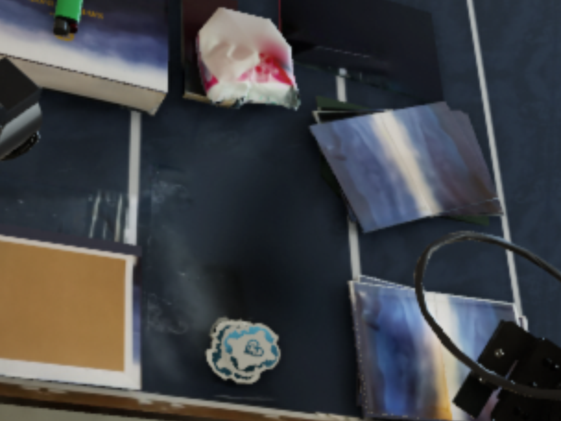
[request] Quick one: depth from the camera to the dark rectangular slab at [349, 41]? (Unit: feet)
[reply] Approximately 4.6 ft.
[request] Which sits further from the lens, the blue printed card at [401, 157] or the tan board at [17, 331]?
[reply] The blue printed card.
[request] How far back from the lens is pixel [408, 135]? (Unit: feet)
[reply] Approximately 4.5 ft.
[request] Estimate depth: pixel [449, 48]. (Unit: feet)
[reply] Approximately 4.9 ft.
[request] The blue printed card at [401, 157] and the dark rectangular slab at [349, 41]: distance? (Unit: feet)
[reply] Approximately 0.6 ft.
